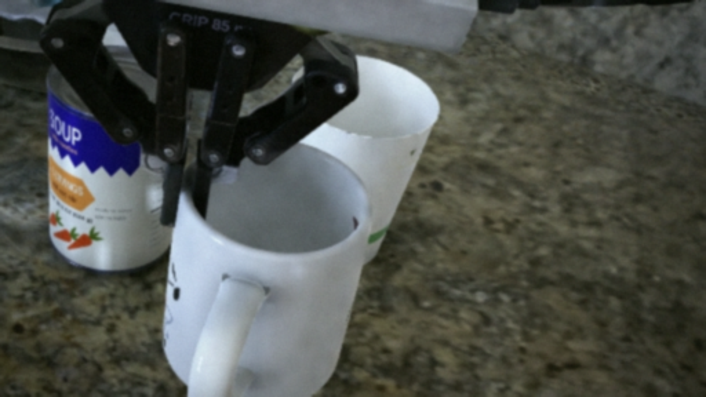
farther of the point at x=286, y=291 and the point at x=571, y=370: The point at x=571, y=370
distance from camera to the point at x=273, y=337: 17.1 inches
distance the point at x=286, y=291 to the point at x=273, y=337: 1.1 inches
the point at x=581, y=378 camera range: 22.7 inches
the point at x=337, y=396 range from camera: 21.0 inches
